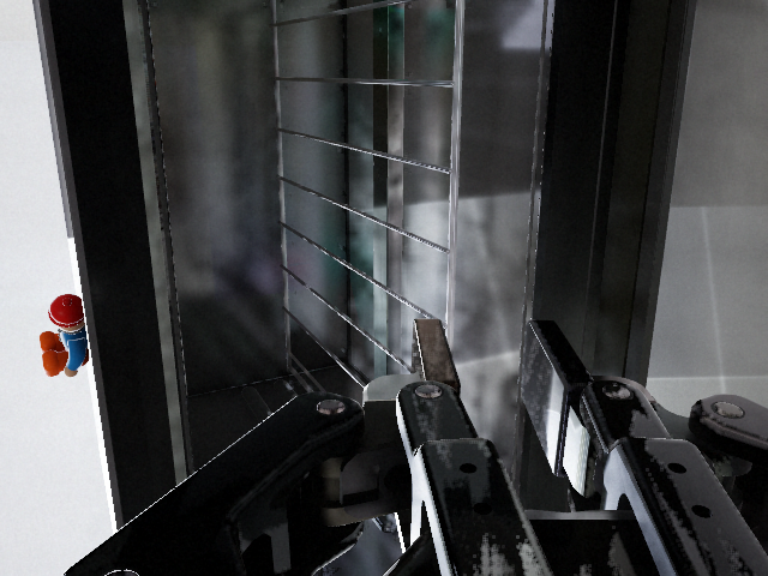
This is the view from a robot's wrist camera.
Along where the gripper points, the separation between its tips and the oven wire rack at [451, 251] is 7 cm.
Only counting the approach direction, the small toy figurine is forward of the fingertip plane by 4 cm.
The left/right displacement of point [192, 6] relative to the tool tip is 12 cm to the left.
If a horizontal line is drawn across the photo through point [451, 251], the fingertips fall below it.
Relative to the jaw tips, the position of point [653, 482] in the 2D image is lower.
